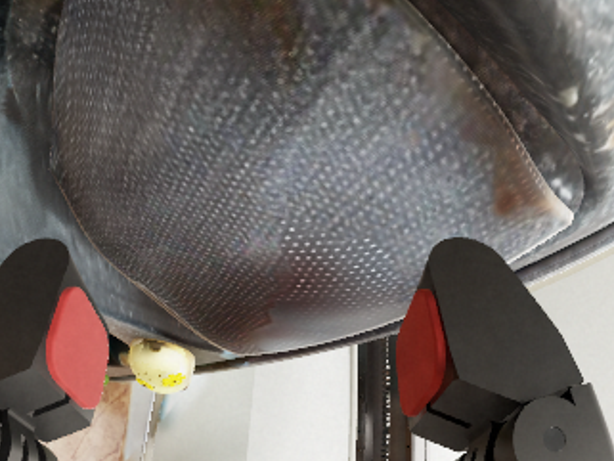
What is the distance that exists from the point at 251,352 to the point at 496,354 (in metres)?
0.351

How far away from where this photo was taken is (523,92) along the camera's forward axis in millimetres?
159

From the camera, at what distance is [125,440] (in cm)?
78.9

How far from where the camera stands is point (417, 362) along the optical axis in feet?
0.305

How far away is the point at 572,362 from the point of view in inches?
2.90

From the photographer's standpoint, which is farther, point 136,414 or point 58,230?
point 136,414

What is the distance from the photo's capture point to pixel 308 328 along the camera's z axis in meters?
0.323

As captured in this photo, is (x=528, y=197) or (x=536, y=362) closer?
(x=536, y=362)

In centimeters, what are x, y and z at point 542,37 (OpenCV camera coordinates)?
(8.6, -6.6, 10.3)

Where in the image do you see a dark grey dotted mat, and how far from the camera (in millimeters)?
[253,90], 188 millimeters

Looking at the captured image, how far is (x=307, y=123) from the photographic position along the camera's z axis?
19.4 centimetres

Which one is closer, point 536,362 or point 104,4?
point 536,362

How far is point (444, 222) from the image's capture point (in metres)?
0.209

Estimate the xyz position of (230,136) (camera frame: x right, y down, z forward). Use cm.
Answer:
(-4.5, -5.5, 21.2)

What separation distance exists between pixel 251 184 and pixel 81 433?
0.881 m

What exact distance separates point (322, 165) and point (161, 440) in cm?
97.7

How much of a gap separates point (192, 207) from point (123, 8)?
0.154 meters

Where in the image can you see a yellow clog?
[178, 366]

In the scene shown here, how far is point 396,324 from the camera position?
30.6cm
